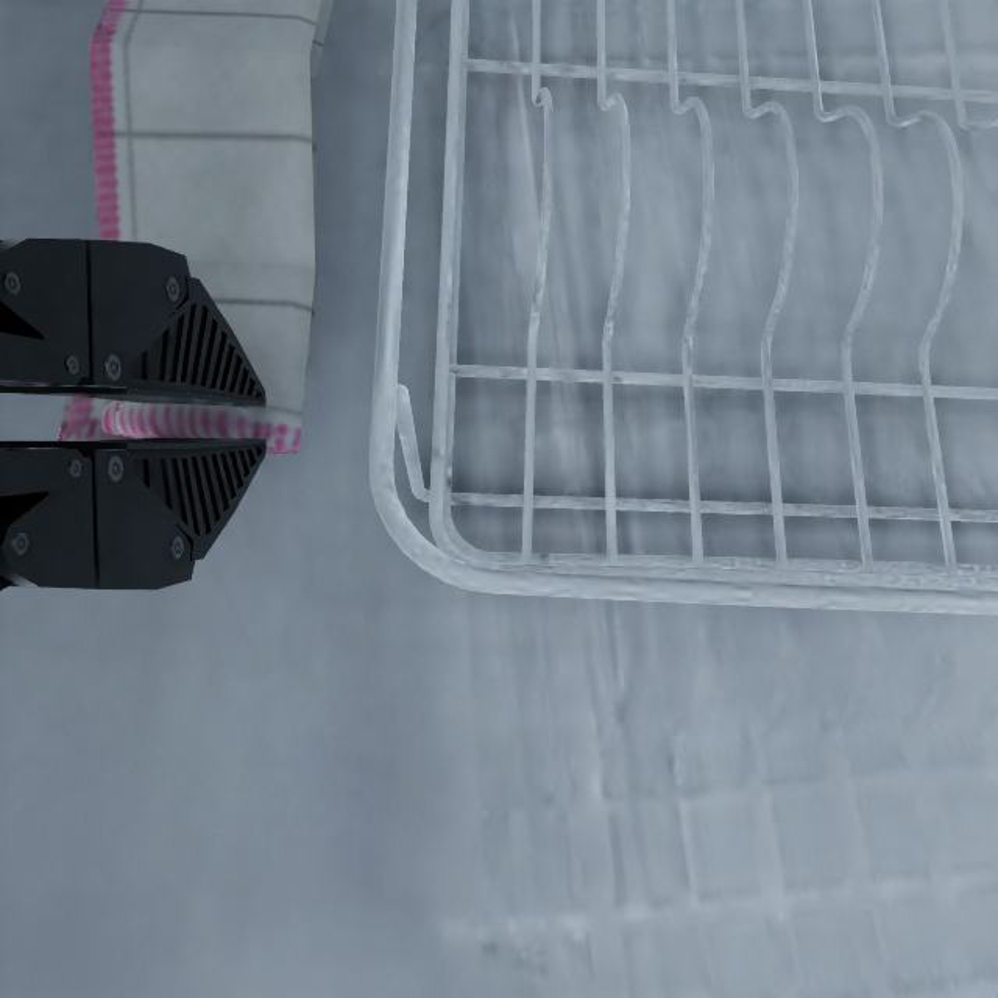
Measured along the approach axis, the fingertips are short of the wire dish rack at x=668, y=573 by 1.3 cm.
Relative to where the jaws point in the wrist view, the wire dish rack at x=668, y=573 is 4.1 cm down.
I need to move sideways to line up with the wire dish rack at x=668, y=573, and the move is 12.1 cm to the right.
